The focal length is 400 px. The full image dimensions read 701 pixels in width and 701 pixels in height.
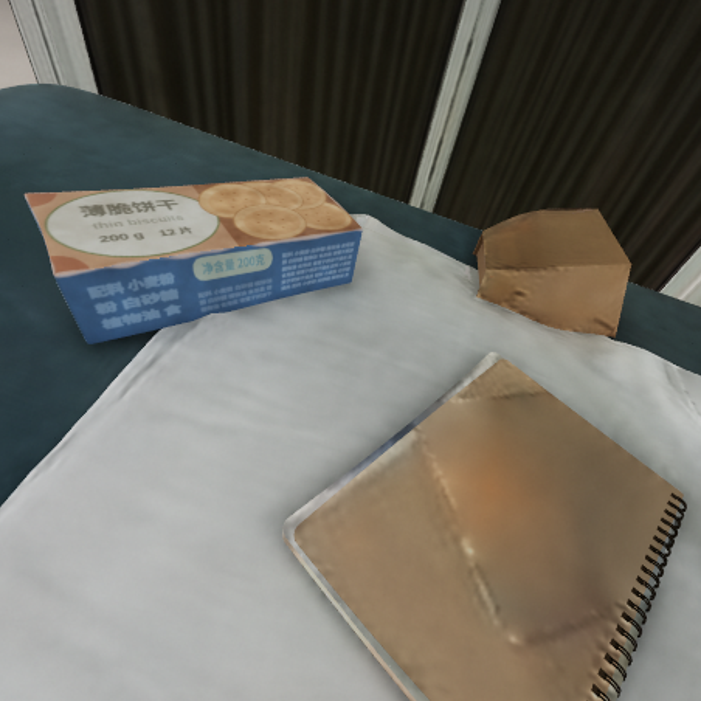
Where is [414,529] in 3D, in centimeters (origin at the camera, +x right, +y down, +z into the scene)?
(3.4, 9.3, 19.7)

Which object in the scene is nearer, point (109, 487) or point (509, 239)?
point (109, 487)

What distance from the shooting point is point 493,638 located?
16.5 centimetres

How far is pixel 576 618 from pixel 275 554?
15.0cm

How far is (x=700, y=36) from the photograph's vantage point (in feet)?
1.668

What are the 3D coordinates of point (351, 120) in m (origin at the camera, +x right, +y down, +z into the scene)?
(0.007, -0.346, 0.656)

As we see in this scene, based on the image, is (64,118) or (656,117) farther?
(656,117)

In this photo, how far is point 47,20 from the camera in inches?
22.98

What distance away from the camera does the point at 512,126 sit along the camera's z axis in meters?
0.627

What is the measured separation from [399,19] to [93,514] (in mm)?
664

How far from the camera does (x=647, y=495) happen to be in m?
0.234

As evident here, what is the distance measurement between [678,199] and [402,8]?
49.0 centimetres

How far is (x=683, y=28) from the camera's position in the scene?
0.510 meters

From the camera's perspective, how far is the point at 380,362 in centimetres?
29.5

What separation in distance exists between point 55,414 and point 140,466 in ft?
0.196

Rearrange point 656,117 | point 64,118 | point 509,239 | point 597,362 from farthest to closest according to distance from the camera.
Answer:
point 656,117 → point 64,118 → point 509,239 → point 597,362

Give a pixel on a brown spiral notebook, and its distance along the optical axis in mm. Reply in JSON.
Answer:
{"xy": [543, 580], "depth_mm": 187}

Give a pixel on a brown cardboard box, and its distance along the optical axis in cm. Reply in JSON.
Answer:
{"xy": [576, 248], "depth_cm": 37.2}

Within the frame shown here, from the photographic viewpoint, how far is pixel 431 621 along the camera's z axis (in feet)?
0.548
